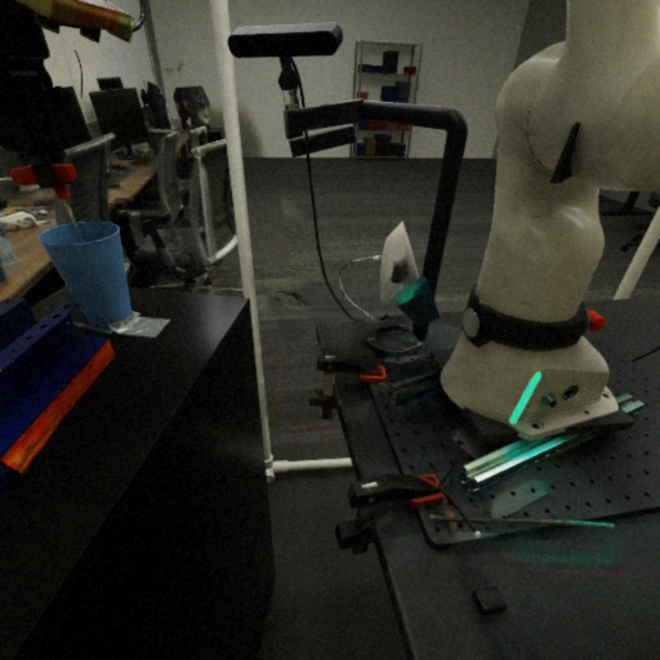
From where this photo was taken, how far away is the spot at (236,482)?
Answer:
0.660 metres.
From where this photo was taken, how far away is the blue cup at (103,259)?
Answer:
0.483 metres.
From where this photo was taken, how far away is the spot at (656,80)?
Answer:
0.239 metres.
From where this photo was taken, how far away is the spot at (126,197)?
Answer:
2.075 metres.
From where this photo was taken, how far away is the spot at (495,264)?
Answer:
0.414 metres.
From where this photo was taken, how far away is the spot at (522,208)?
Answer:
0.394 metres.
